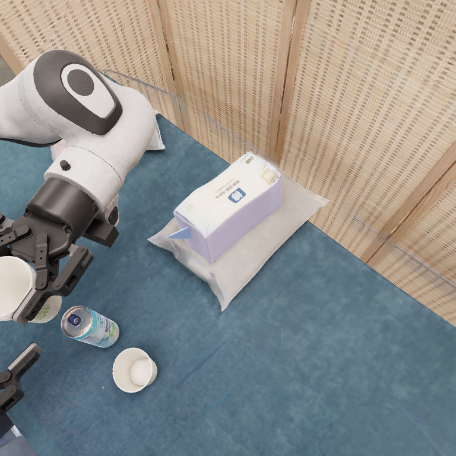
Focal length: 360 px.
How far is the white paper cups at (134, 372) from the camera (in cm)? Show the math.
True span ≈ 7.6 cm
Edges: (117, 355), (147, 385)
Apparent span = √((147 - 117)² + (385 - 355)²) = 42 px
Distance = focal length · true span / apparent span = 360 · 7.6 / 42 = 65.1 cm
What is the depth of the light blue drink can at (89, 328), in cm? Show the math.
True span ≈ 5.7 cm
Edges: (85, 342), (95, 311)
Apparent span = √((95 - 85)² + (342 - 311)²) = 33 px
Distance = focal length · true span / apparent span = 360 · 5.7 / 33 = 62.2 cm
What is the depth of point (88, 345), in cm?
73.0
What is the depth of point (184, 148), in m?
0.922
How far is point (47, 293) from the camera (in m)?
0.410
